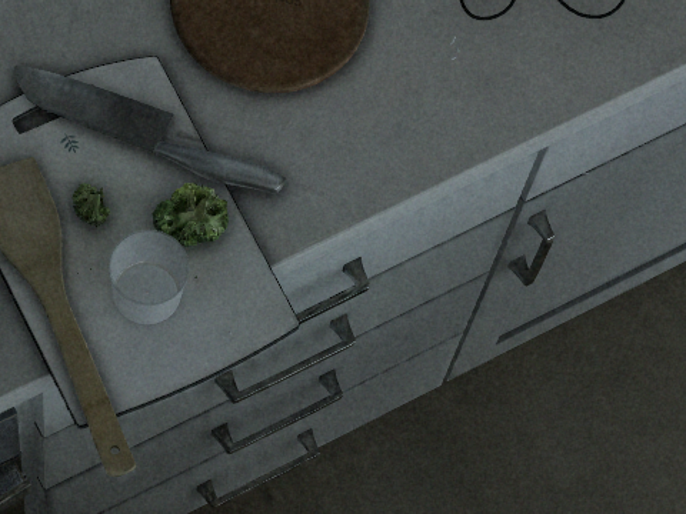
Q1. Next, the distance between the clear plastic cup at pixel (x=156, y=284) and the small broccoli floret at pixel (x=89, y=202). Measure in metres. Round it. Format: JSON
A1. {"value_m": 0.1}

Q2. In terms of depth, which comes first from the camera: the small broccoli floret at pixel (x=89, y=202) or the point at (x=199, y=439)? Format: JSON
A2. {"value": "small broccoli floret at pixel (x=89, y=202)"}

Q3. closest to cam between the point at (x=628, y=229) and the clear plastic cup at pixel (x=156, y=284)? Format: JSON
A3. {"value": "clear plastic cup at pixel (x=156, y=284)"}

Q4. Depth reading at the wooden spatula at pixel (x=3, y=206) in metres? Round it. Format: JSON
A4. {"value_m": 2.2}

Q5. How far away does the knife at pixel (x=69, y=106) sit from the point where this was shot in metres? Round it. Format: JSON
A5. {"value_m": 2.3}

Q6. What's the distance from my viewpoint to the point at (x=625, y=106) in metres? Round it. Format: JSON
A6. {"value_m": 2.4}

